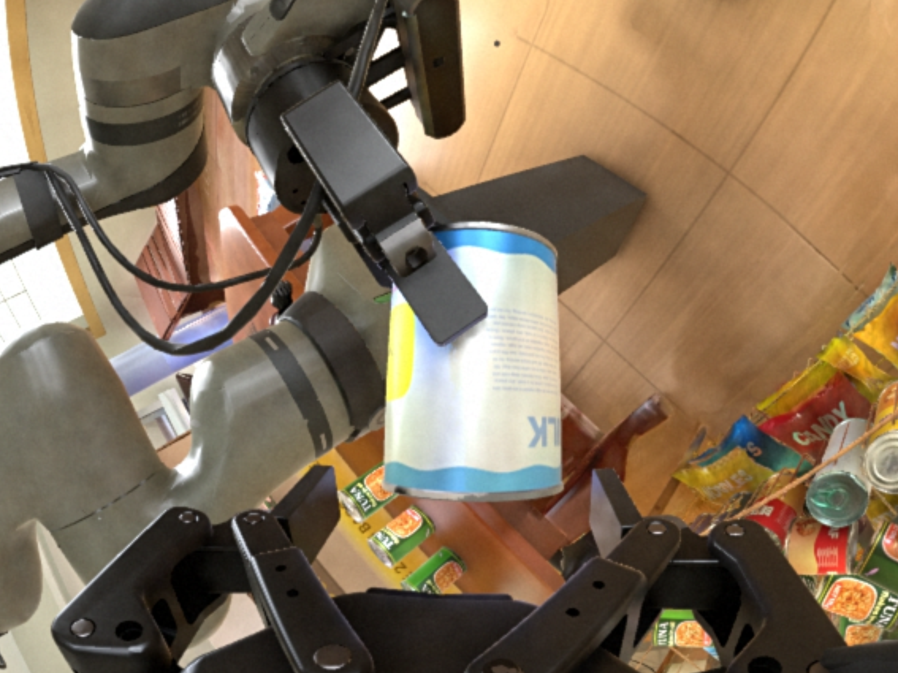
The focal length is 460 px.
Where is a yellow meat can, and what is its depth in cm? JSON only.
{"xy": [892, 469], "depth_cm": 21.4}
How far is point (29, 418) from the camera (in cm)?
16.4
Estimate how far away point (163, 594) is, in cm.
6.6
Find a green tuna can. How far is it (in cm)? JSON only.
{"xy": [436, 577], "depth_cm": 55.4}
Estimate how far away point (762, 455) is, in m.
0.55
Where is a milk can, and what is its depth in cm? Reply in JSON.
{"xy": [506, 426], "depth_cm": 15.1}
